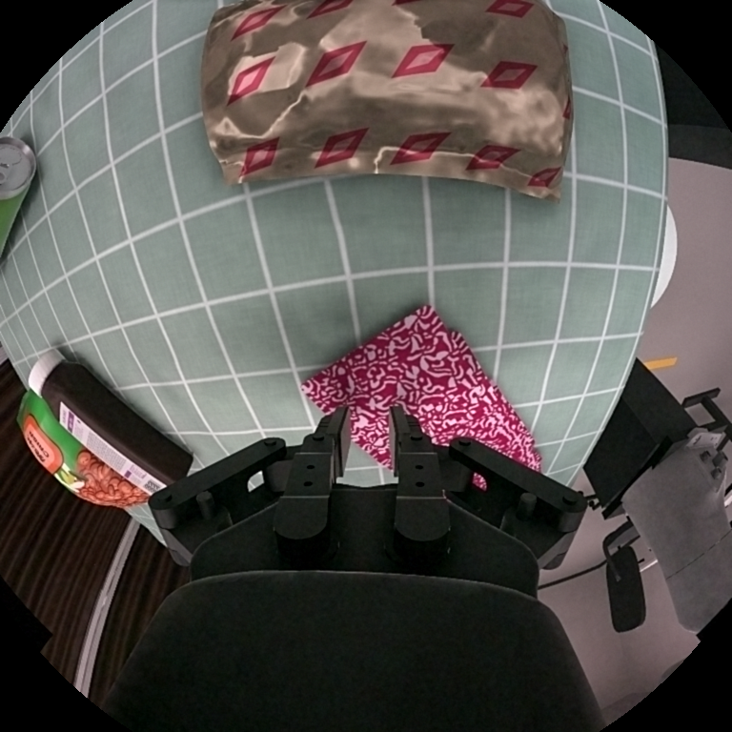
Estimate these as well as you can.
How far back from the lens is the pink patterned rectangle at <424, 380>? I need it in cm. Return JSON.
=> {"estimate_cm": 16.0}
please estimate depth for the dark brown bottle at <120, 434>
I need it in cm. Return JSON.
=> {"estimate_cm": 16.6}
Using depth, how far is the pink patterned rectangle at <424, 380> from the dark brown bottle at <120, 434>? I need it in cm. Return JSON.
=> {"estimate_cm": 21.8}
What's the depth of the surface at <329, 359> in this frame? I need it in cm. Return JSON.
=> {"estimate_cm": 16.2}
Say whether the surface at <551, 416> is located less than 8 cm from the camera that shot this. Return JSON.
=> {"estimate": false}
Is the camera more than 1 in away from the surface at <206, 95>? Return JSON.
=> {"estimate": true}
